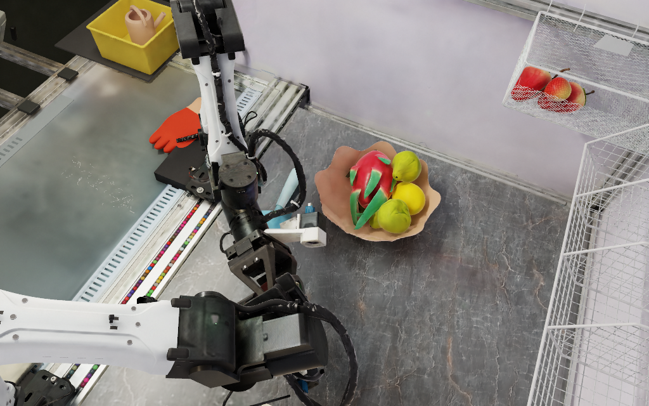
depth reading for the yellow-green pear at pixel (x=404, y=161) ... 103.3 centimetres
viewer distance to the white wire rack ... 63.0 centimetres
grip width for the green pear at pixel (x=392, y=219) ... 6.8 centimetres
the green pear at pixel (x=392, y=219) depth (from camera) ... 97.0 centimetres
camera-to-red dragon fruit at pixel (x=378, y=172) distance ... 101.4 centimetres
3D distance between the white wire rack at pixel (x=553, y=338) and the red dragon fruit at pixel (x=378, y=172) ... 47.9 centimetres
